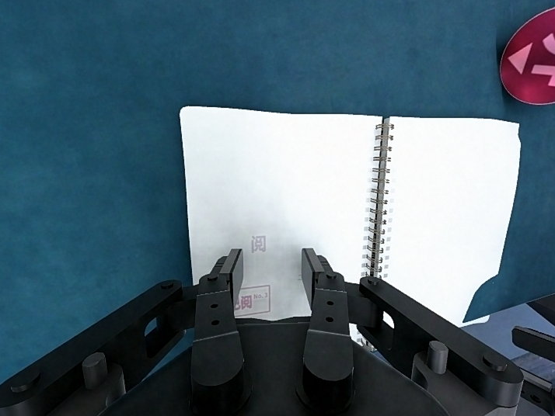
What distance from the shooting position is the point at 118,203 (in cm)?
16.8

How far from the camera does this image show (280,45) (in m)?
0.17

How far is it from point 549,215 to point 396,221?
189mm

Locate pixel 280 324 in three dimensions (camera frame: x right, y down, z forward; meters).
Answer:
(0.001, 0.040, 0.083)

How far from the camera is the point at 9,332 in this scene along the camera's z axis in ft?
0.57

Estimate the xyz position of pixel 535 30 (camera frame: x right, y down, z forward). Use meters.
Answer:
(0.190, -0.130, 0.165)

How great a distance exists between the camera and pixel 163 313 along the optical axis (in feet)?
0.34

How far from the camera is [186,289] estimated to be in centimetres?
11.3

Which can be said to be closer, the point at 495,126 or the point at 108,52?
the point at 108,52

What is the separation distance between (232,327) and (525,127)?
30.5 centimetres

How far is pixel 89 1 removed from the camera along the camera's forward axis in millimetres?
144

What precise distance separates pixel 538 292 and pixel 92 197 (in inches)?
17.29

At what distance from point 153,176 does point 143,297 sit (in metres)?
0.10

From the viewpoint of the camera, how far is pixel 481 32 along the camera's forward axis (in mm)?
188

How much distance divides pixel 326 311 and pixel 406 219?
15.4 cm

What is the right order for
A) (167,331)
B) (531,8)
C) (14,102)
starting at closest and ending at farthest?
(167,331) → (14,102) → (531,8)

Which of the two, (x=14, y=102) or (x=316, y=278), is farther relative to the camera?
(x=14, y=102)

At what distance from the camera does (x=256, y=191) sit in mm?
176

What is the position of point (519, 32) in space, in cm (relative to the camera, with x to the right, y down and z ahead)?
(18.7, -13.5, 17.4)

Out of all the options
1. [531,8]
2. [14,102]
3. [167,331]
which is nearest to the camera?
[167,331]

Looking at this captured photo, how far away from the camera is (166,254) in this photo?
0.592 ft

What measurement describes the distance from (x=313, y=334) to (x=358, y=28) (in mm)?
205

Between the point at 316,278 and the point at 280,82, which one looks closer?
the point at 316,278
